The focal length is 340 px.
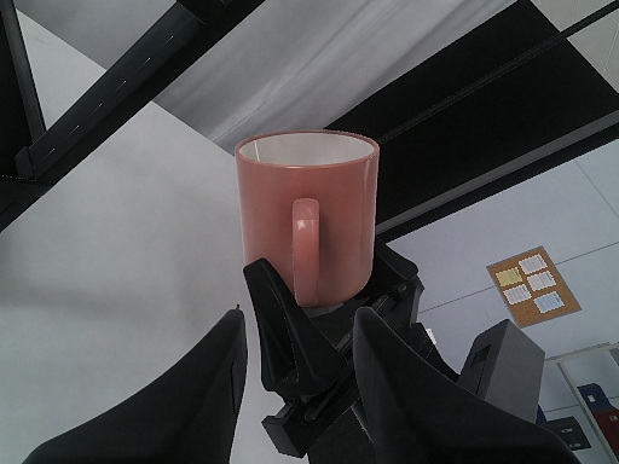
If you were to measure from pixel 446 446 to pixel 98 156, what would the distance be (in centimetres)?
52.8

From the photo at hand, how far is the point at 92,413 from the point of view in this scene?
320 millimetres

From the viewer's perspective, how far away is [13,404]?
0.906ft

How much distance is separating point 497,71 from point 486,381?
48.85 inches

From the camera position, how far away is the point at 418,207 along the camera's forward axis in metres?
1.797

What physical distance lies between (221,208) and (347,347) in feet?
1.636

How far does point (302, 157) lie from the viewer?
0.233 metres

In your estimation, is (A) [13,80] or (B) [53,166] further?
(A) [13,80]

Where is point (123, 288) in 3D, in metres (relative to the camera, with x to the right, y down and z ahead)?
(-0.223, 0.068, 0.405)

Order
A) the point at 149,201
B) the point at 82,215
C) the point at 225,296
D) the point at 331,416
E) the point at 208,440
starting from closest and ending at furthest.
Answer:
the point at 208,440 < the point at 331,416 < the point at 82,215 < the point at 149,201 < the point at 225,296

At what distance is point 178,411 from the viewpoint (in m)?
0.063

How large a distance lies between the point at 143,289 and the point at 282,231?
329mm

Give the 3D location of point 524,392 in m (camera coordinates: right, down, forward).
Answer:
(0.097, 0.072, 0.152)

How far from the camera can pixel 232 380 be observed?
3.69 inches

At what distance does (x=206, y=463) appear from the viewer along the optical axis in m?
0.069

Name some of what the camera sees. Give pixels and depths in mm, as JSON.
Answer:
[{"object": "pink mug", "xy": [284, 218], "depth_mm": 169}]

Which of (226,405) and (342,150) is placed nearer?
(226,405)

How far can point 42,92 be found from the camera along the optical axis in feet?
1.403
